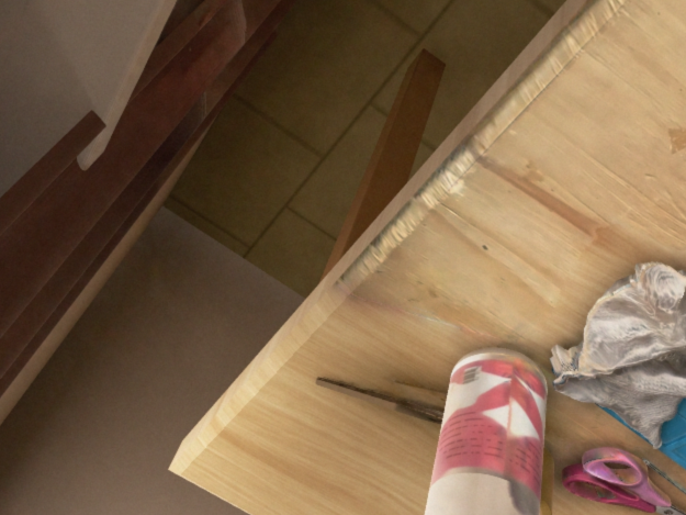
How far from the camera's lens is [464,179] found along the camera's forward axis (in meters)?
0.371

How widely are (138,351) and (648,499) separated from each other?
1.052 m

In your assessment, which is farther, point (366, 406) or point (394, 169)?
point (394, 169)

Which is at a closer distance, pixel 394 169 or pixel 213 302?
pixel 394 169

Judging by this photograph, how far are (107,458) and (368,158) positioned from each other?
0.701m

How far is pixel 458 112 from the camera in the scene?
127.6cm

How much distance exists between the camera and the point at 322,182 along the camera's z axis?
1447mm

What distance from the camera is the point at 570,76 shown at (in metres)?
0.323

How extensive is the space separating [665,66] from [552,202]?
0.276 ft

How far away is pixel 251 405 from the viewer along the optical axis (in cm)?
54.2

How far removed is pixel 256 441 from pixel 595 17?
39.9cm

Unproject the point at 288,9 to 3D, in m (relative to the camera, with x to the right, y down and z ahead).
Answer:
(-0.051, -0.232, 0.684)

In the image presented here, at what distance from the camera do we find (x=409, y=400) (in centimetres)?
49.2

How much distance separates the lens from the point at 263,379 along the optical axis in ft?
1.707

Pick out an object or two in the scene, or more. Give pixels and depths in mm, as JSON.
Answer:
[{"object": "pink handled scissors", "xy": [619, 484], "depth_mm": 478}, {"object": "rag", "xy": [600, 370], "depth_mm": 394}]

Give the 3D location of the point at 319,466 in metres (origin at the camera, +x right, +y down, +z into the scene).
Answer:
(-0.018, 0.162, 0.570)

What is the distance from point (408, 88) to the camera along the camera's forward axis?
1111 mm

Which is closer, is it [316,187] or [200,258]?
[316,187]
